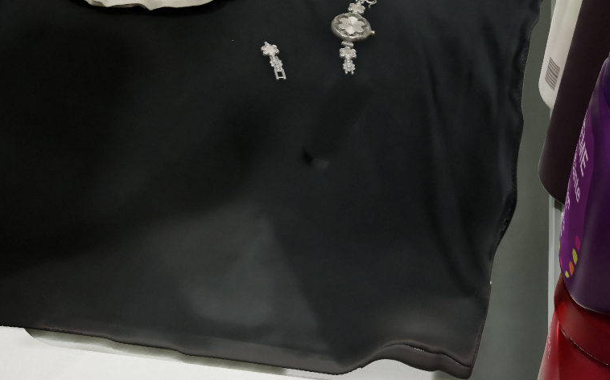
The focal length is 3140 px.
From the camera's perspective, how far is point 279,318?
2.037 meters

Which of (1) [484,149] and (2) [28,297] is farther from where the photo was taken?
(1) [484,149]

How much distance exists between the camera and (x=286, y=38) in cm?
223.6

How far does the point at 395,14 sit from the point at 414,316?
315 mm

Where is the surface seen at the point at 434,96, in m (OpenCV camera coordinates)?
(0.092, -0.066, 2.211)

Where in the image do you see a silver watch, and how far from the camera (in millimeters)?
(349, 31), 2237 millimeters

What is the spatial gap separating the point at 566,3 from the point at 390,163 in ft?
0.536

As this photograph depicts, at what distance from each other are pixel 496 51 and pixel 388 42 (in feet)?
0.259

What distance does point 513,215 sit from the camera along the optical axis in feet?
6.998

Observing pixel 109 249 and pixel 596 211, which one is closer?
pixel 596 211

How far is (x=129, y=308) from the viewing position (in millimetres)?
2026

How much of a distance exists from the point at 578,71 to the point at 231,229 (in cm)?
25.3

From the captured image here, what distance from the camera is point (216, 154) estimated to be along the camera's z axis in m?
2.140

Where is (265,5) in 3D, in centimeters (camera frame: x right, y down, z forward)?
(-2.8, -13.3, 225.9)

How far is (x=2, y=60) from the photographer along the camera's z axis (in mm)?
2179

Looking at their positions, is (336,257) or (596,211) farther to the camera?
(336,257)

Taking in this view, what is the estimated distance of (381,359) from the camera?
2002mm

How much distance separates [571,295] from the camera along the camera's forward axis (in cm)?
184.5
